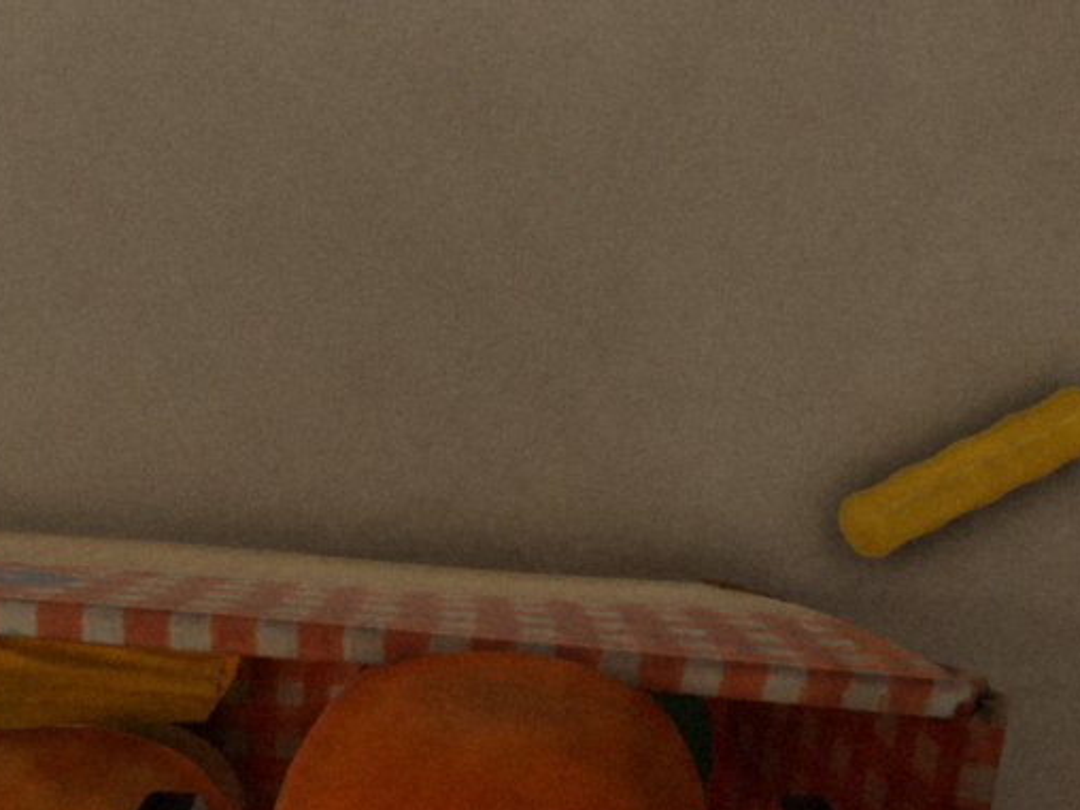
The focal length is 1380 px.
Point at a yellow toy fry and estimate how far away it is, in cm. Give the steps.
Location: (885, 524)
Edges: (958, 440), (990, 503)
Span in pixels = sqrt((990 - 958)^2 + (503 - 440)^2) = 71 px
True span ≈ 1.3 cm
Depth = focal length * true span / span in pixels = 1380 * 1.3 / 71 = 25.3 cm
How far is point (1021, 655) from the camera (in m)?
0.28
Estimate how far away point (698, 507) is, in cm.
27.2
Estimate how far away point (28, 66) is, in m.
0.25
